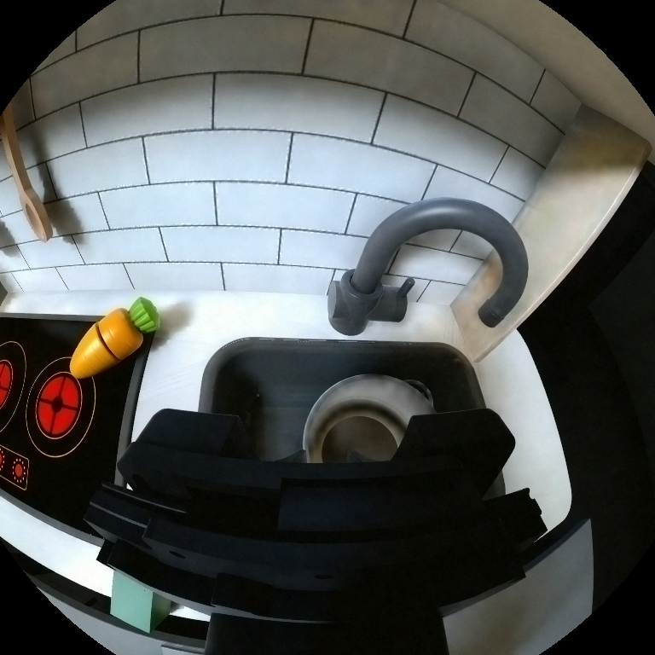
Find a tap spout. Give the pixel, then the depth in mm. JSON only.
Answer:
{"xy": [391, 227], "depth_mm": 153}

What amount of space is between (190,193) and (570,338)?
2.00 metres

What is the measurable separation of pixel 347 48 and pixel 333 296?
178 mm

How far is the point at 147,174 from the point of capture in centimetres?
13.4

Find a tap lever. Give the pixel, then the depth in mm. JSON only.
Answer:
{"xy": [402, 296], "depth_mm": 215}

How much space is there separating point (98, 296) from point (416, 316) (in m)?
0.33

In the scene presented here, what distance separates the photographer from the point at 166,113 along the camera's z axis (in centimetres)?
10.4

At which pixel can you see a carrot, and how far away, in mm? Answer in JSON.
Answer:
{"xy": [92, 355], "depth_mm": 142}

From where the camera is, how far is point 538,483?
173 mm

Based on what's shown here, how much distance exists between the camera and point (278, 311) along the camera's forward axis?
0.24 meters

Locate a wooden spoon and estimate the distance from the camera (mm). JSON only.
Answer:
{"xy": [44, 224], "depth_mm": 112}

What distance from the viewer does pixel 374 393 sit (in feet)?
0.82

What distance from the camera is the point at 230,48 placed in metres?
0.08

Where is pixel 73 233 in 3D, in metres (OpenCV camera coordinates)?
(-0.223, -0.083, 0.151)

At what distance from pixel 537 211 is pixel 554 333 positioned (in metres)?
1.54

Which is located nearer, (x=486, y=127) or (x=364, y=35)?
(x=364, y=35)

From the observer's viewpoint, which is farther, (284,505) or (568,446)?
(568,446)

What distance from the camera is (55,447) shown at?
116 mm

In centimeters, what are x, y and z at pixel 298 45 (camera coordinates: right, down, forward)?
(-1.5, -14.8, 8.5)

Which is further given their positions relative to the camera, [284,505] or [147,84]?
[147,84]

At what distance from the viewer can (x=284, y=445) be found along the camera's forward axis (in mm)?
227
